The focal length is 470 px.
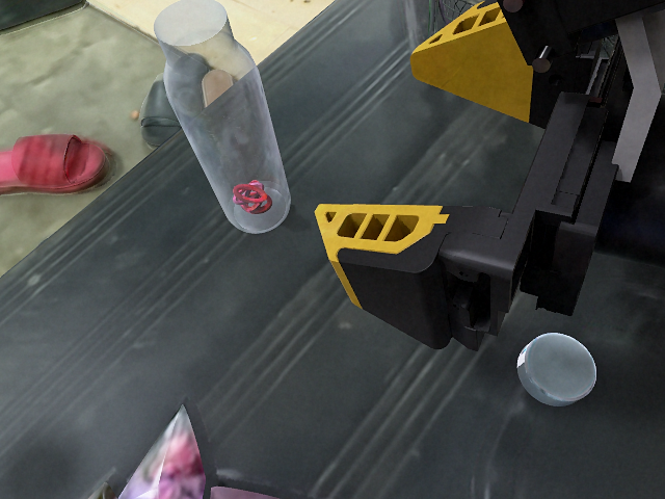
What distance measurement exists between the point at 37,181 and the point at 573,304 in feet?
3.06

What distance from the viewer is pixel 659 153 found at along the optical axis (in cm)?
13.8

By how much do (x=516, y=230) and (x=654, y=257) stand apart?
6.0cm

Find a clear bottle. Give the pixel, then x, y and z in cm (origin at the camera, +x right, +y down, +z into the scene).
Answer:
[216,89], at (-5.1, -7.0, 20.6)

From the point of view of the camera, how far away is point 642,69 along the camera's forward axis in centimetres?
11.0

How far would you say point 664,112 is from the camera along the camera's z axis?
14.2 centimetres

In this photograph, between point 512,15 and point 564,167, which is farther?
point 564,167

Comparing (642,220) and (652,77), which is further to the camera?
(642,220)

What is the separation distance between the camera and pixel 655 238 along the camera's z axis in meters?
0.14

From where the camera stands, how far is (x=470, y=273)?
13.0 cm

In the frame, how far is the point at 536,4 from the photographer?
10.5 centimetres

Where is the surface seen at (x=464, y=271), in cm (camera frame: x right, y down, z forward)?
(3.7, 0.6, 13.0)

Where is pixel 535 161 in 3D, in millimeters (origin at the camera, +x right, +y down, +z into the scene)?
(60, -26, 138)

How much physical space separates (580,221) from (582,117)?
0.04 m

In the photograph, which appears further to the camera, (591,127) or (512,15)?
(591,127)

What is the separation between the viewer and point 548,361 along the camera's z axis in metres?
0.25

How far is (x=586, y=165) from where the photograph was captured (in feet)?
0.44

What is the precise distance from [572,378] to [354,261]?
0.16 m

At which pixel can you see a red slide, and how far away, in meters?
(22, 164), 0.829 meters
